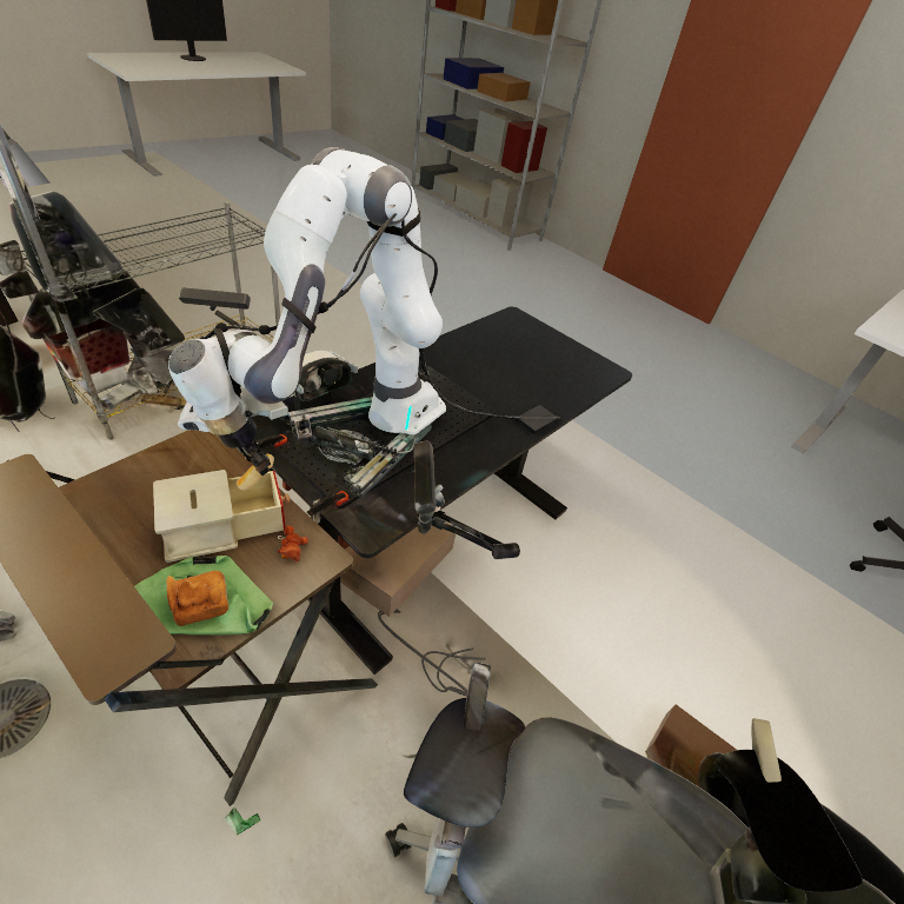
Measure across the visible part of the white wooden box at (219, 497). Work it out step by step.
Actual span: about 18.2 cm
Edges: (215, 470), (228, 549)
Span in the image = sqrt((228 - 215)^2 + (549 - 470)^2) = 80 px
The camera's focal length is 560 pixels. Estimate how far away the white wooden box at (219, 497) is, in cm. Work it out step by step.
Depth = focal length * actual span / span in the image = 560 * 18.2 / 80 = 127.4 cm
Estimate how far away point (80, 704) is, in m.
1.65
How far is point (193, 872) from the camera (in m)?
1.41
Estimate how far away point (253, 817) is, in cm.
151.1
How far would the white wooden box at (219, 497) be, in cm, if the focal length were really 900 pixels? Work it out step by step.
Depth = focal length * actual span / span in the image = 900 * 18.2 / 80 = 204.8 cm
